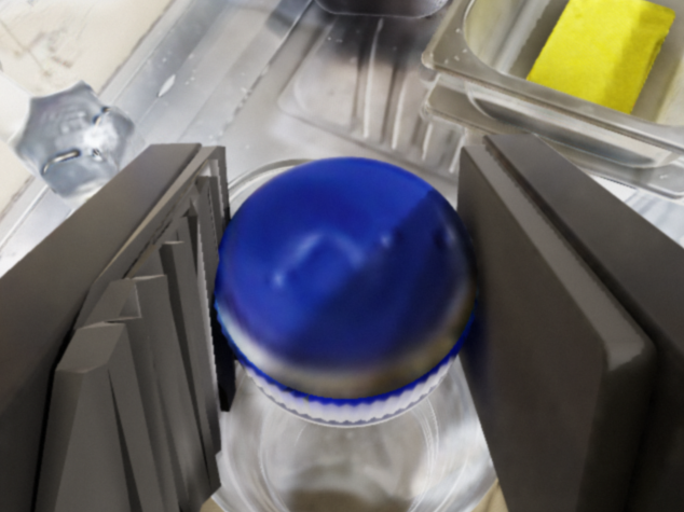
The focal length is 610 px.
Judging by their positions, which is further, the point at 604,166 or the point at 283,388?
the point at 604,166

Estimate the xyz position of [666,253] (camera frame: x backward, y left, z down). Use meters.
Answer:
(-0.045, -0.024, 0.000)

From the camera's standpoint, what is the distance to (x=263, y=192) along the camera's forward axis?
2.81 inches

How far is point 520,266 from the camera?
0.052 meters

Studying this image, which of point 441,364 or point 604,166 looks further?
point 604,166

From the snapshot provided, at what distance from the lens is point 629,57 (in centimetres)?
43.8

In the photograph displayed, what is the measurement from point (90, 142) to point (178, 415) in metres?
0.125

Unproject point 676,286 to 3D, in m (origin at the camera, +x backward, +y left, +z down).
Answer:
(-0.040, -0.022, 0.002)

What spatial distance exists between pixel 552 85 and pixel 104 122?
1.167 ft

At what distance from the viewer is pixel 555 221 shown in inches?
2.04

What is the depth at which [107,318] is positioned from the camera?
40mm

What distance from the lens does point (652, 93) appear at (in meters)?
0.451

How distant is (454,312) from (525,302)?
1.5 cm

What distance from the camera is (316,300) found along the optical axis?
0.216 ft

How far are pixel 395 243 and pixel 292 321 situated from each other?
1.4 cm

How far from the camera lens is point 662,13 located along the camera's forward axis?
1.480 feet

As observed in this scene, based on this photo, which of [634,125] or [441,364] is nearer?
[441,364]
